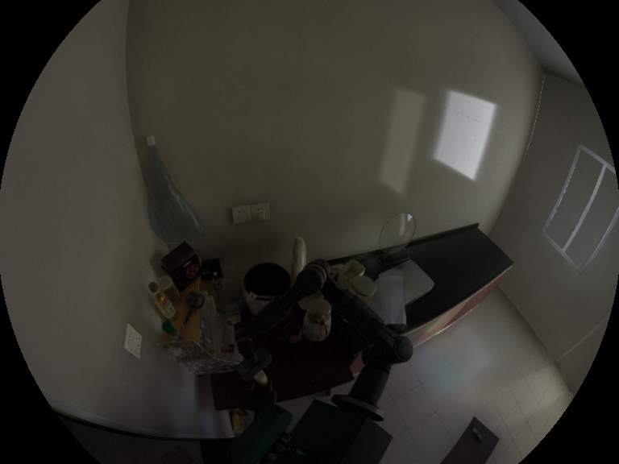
distance between the white kettle at (317, 329) and the white wire rack at (180, 316) (m): 0.620
farther from viewpoint the black box at (178, 261) vs the white kettle at (317, 329): white kettle
more remote of the point at (432, 296) and the point at (366, 7): point at (432, 296)
the black box at (178, 261) to the plastic bag at (171, 223) dist (m): 0.161
farther item, the plastic bag at (171, 223) vs the point at (439, 313): point at (439, 313)
depth offset the point at (381, 218) relative to the white wire rack at (180, 316) (m): 0.578
the point at (393, 99) camera depth (m): 0.827
